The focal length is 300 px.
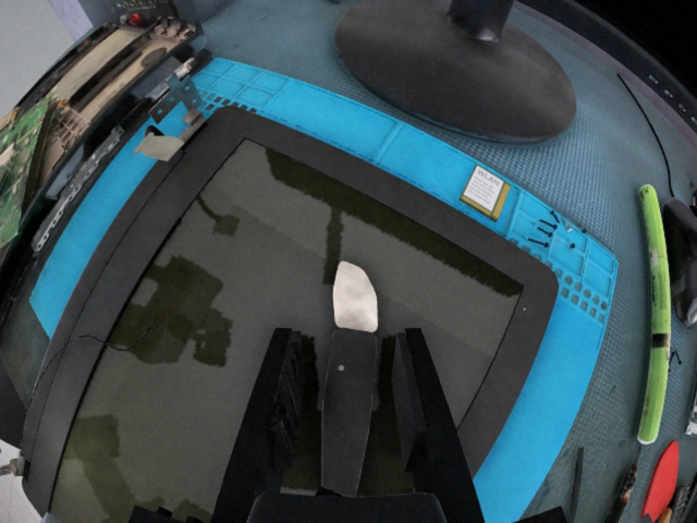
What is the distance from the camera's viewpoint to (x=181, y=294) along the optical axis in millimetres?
141

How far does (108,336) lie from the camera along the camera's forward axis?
131mm

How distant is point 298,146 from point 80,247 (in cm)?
17.3

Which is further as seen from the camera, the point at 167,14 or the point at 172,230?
the point at 167,14

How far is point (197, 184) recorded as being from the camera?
158 mm

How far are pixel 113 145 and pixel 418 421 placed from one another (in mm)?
265

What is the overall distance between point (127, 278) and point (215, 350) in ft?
0.23

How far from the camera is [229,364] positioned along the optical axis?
0.13 meters

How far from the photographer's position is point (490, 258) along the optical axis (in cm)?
14.6

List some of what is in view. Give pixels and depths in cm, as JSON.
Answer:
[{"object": "black screen panel", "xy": [137, 255], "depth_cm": 14.5}, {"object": "monitor", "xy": [433, 51], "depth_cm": 18.8}, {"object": "bright green tube", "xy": [653, 226], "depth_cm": 15.3}, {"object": "small wireless card", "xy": [494, 190], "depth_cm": 16.5}]

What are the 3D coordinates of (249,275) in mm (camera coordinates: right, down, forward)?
(-49, 7, 144)

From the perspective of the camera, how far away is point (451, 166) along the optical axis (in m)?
0.17

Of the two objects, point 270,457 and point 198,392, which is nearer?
point 270,457

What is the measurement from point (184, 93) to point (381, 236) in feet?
0.51

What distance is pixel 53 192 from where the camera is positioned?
0.15m

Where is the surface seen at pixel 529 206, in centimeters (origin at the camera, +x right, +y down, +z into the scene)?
(11.5, -3.5, 16.6)

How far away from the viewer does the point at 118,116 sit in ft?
0.56

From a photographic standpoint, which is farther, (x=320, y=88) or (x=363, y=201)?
(x=320, y=88)
